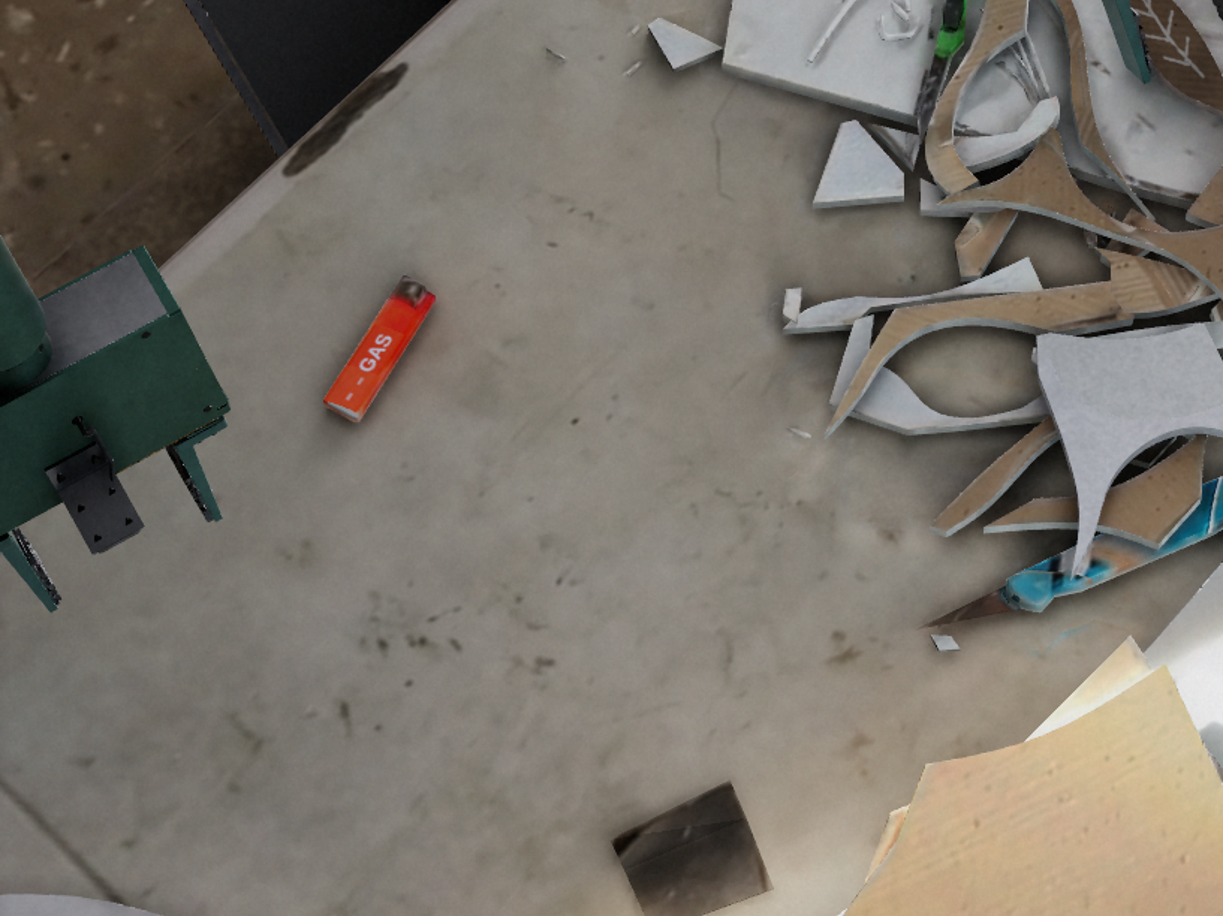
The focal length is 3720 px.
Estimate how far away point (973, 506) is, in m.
2.021
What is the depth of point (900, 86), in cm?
210.7
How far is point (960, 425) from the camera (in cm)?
204.7
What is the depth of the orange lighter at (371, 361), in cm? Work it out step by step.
True size ≈ 8.8 cm
Opposite edges: (338, 414), (422, 283)
Apparent size = √((422 − 338)² + (414 − 283)²) = 156 px
Distance = focal length × true size ÷ apparent size = 3720 × 8.8 ÷ 156 = 209.8 cm
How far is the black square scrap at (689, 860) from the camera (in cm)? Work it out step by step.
True size ≈ 7.0 cm
Opposite edges: (631, 886), (752, 834)
Apparent size = √((752 − 631)² + (886 − 834)²) = 132 px
Distance = focal length × true size ÷ apparent size = 3720 × 7.0 ÷ 132 = 197.3 cm
